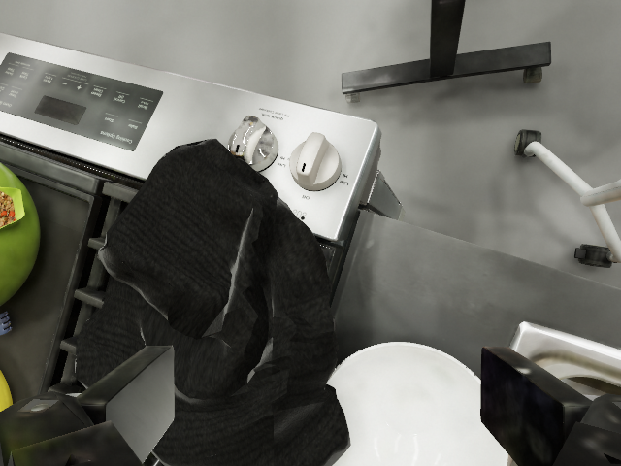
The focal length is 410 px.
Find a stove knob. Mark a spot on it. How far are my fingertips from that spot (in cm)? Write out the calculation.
Where the fingertips would meet: at (326, 365), depth ≈ 12.8 cm
Stove knob: at (260, 154), depth ≈ 41.2 cm
Forward = object depth - fingertip depth = 41.2 - 12.8 = 28.4 cm
Right of the fingertips ≈ -5.7 cm
Down from the fingertips ≈ -11.9 cm
Distance = √(forward² + right² + down²) = √(28.4² + (-5.7)² + (-11.9)²) = 31.3 cm
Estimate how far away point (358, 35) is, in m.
1.34
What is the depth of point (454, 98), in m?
1.26
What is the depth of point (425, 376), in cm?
42.6
